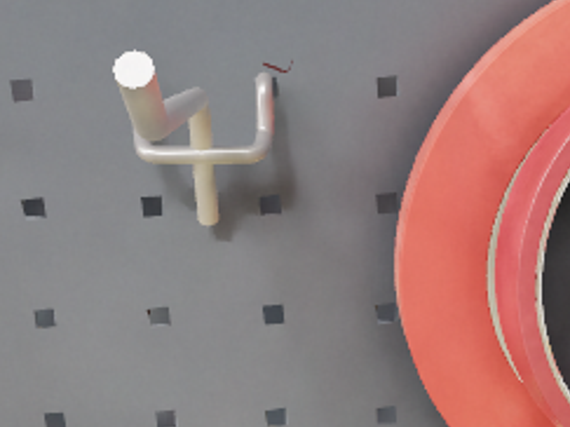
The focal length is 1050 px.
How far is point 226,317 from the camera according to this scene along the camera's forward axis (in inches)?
8.79

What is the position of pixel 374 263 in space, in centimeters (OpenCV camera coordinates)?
(1.9, 1.1, 22.0)

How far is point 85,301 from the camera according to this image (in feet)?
0.731

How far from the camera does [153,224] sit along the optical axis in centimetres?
21.8

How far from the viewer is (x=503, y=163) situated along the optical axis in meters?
0.199

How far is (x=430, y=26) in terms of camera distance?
20.6 cm

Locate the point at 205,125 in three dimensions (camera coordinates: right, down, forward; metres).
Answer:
(-0.015, -0.016, 0.198)

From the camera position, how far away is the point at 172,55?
20.9 cm

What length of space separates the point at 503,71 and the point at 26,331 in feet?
0.370

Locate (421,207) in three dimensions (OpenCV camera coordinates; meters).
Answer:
(0.026, -0.001, 0.201)

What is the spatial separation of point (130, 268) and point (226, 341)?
2.6 cm

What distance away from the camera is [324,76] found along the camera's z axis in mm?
209

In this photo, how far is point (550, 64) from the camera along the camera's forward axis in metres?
0.196

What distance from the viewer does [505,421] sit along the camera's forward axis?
209 millimetres
